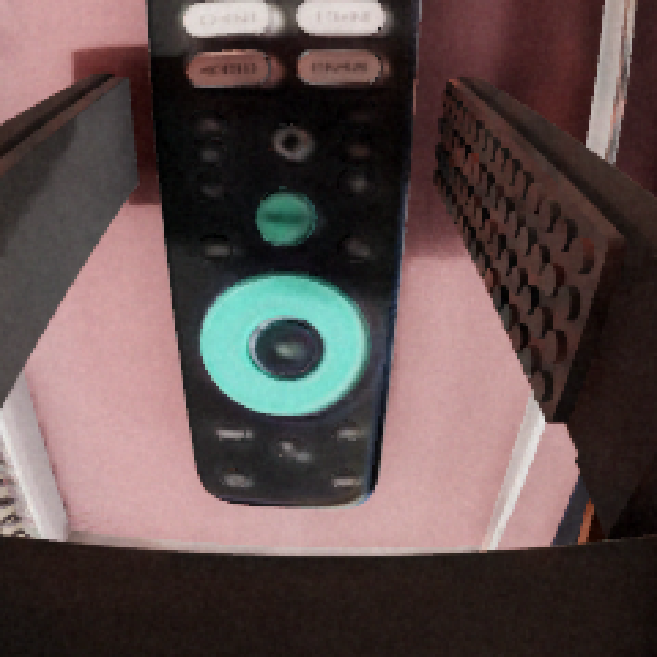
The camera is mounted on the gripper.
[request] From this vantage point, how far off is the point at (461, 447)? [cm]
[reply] 15.5 centimetres.
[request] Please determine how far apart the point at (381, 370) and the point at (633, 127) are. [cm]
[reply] 7.6 centimetres.
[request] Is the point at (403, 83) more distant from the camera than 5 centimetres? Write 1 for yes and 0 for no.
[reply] 1
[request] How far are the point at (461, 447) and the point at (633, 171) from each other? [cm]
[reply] 8.3 centimetres.
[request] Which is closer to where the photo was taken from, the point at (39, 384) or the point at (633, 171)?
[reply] The point at (633, 171).
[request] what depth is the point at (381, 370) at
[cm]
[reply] 12.0 centimetres.
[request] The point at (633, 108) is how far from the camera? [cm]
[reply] 11.0 centimetres.
